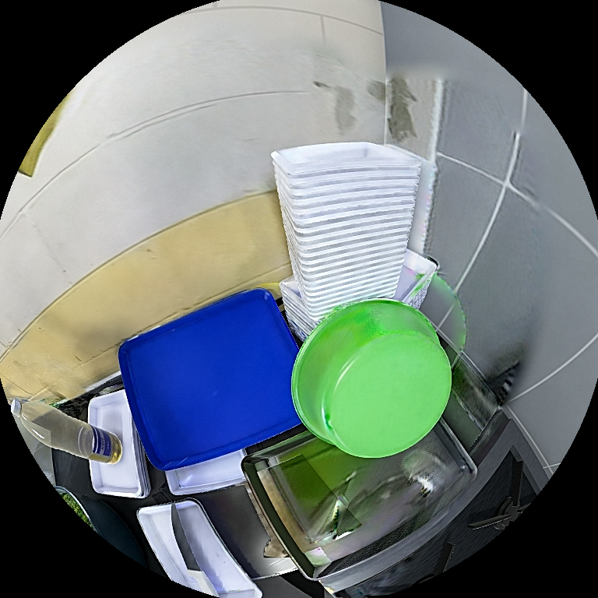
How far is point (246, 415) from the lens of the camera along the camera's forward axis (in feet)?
1.345

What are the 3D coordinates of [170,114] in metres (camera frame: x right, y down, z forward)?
(-0.201, -0.290, 0.199)

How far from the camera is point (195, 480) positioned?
1.058 feet

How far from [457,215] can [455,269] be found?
133 mm

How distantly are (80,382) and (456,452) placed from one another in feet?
3.468

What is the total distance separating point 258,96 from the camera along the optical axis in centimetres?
24.5

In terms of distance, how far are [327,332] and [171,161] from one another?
39.2 centimetres

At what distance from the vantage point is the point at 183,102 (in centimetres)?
19.6

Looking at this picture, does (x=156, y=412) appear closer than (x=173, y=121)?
No

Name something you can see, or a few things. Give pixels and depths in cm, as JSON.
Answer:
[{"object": "bright blue tray", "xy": [187, 386], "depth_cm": 41.6}, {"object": "green plastic basin", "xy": [349, 390], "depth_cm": 26.7}, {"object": "clear bottle", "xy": [111, 448], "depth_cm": 28.9}]

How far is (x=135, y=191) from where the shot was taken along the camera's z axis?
25.2 centimetres

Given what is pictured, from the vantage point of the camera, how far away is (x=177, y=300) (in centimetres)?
44.1

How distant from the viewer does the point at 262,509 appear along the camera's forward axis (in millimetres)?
265

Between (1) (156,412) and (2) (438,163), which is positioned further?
(1) (156,412)

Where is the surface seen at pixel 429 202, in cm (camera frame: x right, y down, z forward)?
(31.1, -22.9, 40.6)

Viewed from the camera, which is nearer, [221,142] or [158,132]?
[158,132]

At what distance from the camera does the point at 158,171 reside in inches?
10.02

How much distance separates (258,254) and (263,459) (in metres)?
0.463
